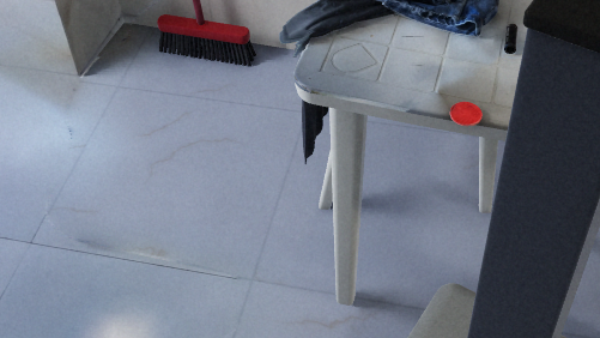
Say whether the grey trousers at (328,8) is located less than 0.7 metres from the camera that shot this. Answer yes or no.
no
Need to know if the spot at (593,5) is further from the camera than the red broom at (197,29). Answer yes or no.
no
which of the spot at (91,26) and the spot at (563,295) does the camera see from farther away
the spot at (91,26)
